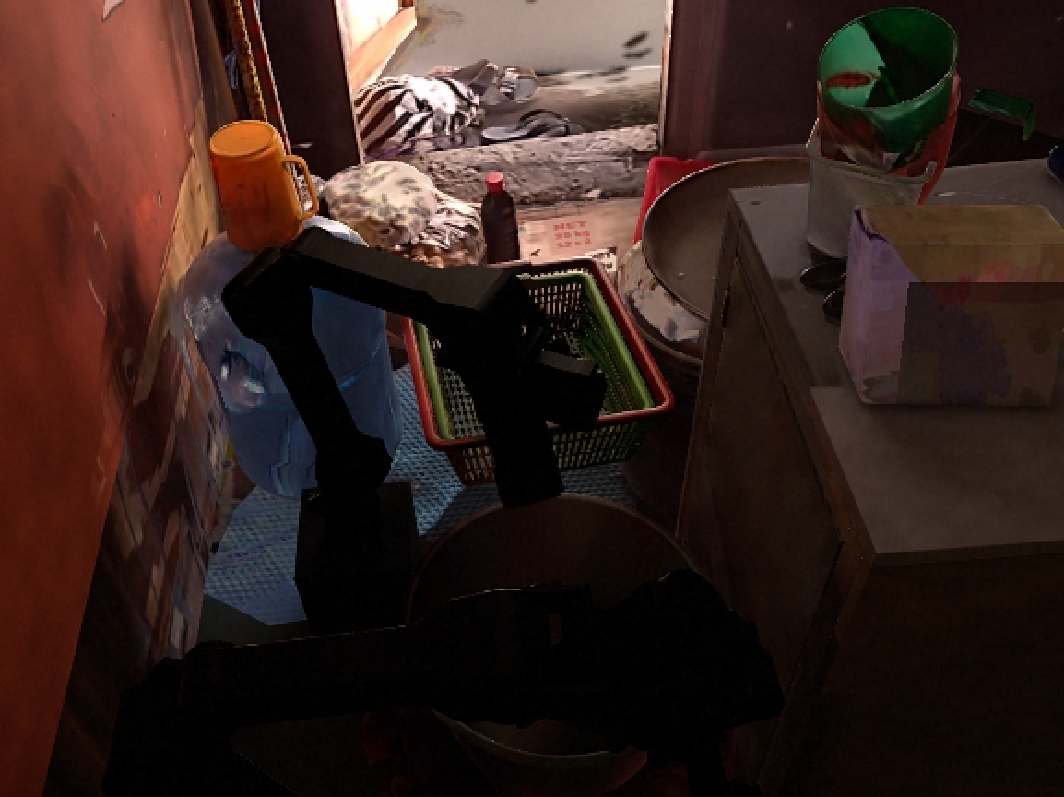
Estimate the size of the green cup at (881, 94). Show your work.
Physical size ≈ 12.0 cm
Edge pixels: (869, 167), (897, 7)
Size in the image = sqrt((897 - 869)^2 + (167 - 7)^2) = 162 px
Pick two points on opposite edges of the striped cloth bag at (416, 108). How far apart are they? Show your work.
Physical size ≈ 12.2 cm
Edge pixels: (407, 75), (424, 136)
Size in the image = sqrt((424 - 407)^2 + (136 - 75)^2) = 63 px
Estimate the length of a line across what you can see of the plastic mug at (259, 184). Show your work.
Physical size ≈ 11.4 cm
Edge pixels: (217, 194), (309, 173)
Size in the image = sqrt((309 - 217)^2 + (194 - 173)^2) = 94 px
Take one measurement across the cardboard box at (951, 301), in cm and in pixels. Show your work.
Physical size ≈ 14.2 cm
Edge pixels: (951, 205), (951, 405)
Size in the image = 405 - 205 = 200 px
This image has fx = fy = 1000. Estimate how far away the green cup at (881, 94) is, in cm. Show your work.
Distance = focal length * physical size / size in the image = 1000 * 12.0 / 162 = 74.1 cm
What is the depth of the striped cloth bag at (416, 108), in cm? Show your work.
Distance = focal length * physical size / size in the image = 1000 * 12.2 / 63 = 193.7 cm
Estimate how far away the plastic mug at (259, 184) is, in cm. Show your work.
Distance = focal length * physical size / size in the image = 1000 * 11.4 / 94 = 121.3 cm
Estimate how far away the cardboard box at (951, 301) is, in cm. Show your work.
Distance = focal length * physical size / size in the image = 1000 * 14.2 / 200 = 71.0 cm
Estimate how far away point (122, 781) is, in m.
0.640
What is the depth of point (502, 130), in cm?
212.1
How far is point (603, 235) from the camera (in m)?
1.907
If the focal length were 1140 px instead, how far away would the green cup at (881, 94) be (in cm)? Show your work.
Distance = focal length * physical size / size in the image = 1140 * 12.0 / 162 = 84.4 cm
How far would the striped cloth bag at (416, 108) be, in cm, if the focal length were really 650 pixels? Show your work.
Distance = focal length * physical size / size in the image = 650 * 12.2 / 63 = 125.9 cm
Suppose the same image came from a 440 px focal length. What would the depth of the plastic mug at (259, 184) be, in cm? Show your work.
Distance = focal length * physical size / size in the image = 440 * 11.4 / 94 = 53.4 cm
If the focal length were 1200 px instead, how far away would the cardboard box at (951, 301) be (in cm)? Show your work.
Distance = focal length * physical size / size in the image = 1200 * 14.2 / 200 = 85.2 cm
